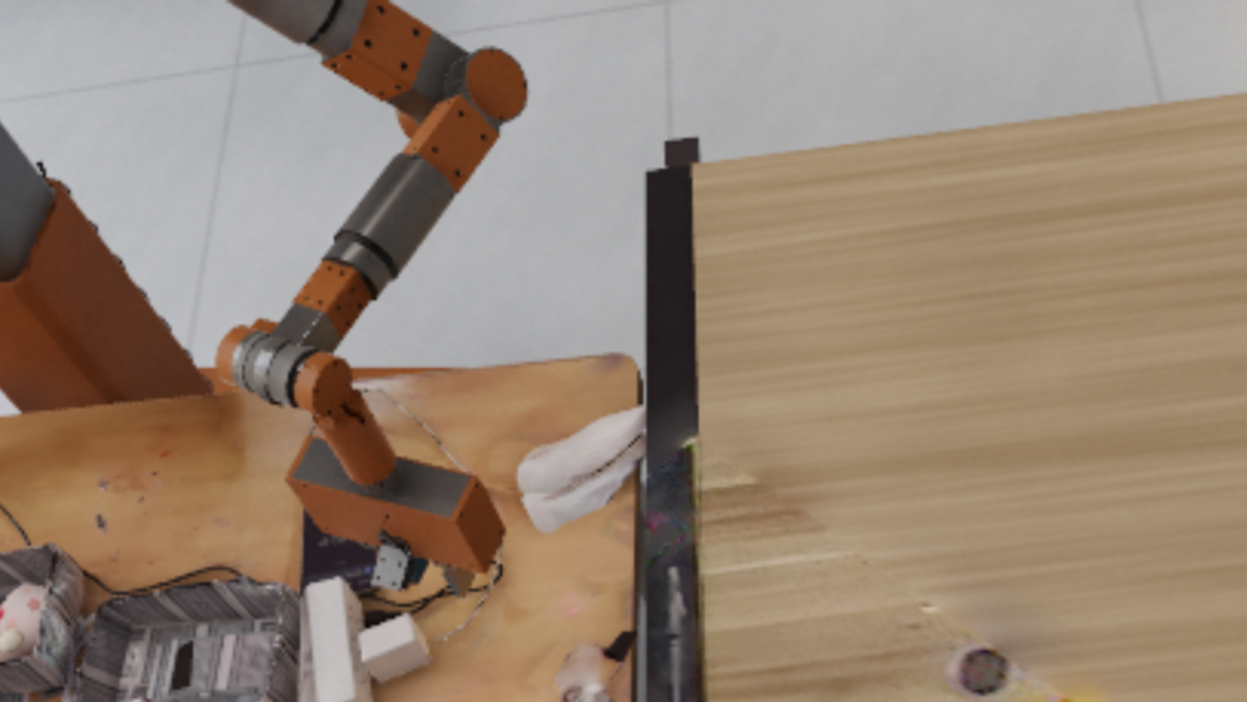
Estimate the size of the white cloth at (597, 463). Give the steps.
Actual size: about 13.1 cm
Endpoints: (524, 500), (646, 439)
Apparent size = sqrt((646 - 524)^2 + (500 - 439)^2) = 136 px
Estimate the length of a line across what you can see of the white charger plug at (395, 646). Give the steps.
Actual size: about 5.8 cm
Endpoints: (361, 660), (422, 636)
Apparent size = sqrt((422 - 361)^2 + (660 - 636)^2) = 66 px
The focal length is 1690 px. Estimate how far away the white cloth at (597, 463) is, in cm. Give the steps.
Depth = focal length * actual size / apparent size = 1690 * 13.1 / 136 = 162.8 cm
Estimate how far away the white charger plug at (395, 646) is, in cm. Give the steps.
Depth = focal length * actual size / apparent size = 1690 * 5.8 / 66 = 148.5 cm
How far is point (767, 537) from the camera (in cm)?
155.1
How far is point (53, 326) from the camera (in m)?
1.745
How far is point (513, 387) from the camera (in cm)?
171.7
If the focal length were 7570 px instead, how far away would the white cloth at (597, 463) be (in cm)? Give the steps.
Depth = focal length * actual size / apparent size = 7570 * 13.1 / 136 = 729.2 cm
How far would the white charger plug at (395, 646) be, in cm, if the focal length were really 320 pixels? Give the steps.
Depth = focal length * actual size / apparent size = 320 * 5.8 / 66 = 28.1 cm
